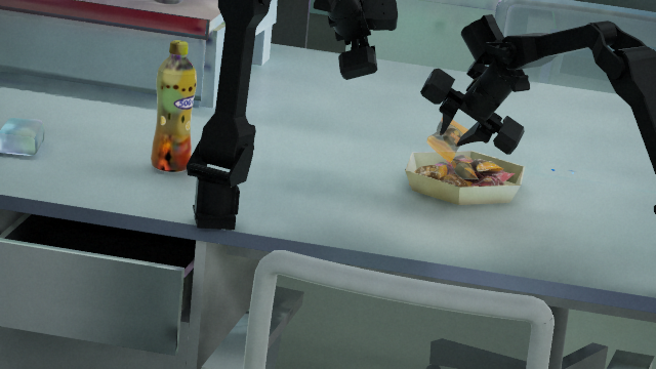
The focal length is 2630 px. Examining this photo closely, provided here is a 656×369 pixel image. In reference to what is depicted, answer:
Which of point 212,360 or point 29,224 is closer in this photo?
point 212,360

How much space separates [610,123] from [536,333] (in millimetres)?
1504

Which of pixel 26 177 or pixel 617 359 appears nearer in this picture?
pixel 617 359

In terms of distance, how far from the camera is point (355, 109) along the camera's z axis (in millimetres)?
4975

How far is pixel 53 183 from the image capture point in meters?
4.367

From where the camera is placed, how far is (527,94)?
17.023 feet

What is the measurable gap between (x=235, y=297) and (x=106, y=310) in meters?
0.429

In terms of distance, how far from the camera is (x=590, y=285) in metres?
4.120

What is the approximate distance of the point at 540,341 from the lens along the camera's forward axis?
11.807 feet

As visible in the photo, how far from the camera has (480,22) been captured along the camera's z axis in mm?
4389

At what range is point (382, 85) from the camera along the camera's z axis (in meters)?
5.157

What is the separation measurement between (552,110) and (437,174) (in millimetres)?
651

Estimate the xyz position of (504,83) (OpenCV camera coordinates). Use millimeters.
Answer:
(293, -167, 4351)

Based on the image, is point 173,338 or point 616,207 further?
point 616,207

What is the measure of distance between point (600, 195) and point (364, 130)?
495 mm

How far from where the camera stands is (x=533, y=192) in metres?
4.567

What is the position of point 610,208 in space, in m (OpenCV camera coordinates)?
(0.485, 0.041, 4.516)
